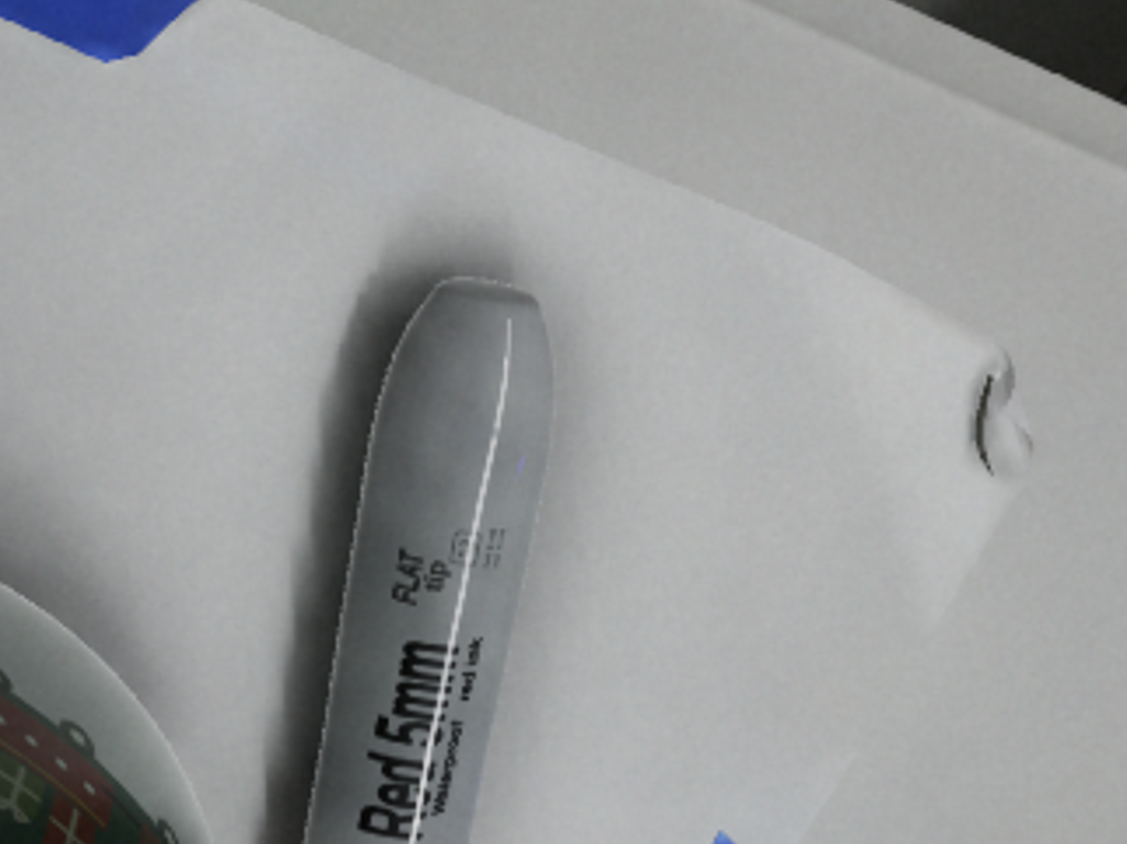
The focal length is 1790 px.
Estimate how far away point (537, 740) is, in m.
0.244
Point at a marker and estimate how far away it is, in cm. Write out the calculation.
Location: (456, 506)
Edge pixels: (343, 595), (514, 626)
Apparent size = √((514 − 343)² + (626 − 595)²) = 174 px
True size ≈ 2.1 cm
Distance from the camera = focal length × true size / apparent size = 1790 × 2.1 / 174 = 21.6 cm
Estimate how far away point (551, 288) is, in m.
0.214
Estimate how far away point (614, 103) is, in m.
0.204
